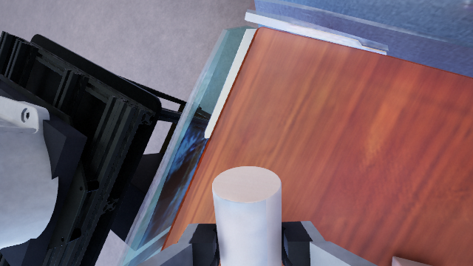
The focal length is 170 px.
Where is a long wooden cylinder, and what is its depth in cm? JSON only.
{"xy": [235, 215], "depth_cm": 6.0}
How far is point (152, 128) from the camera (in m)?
0.24
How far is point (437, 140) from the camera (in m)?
0.12
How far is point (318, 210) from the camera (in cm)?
13.5
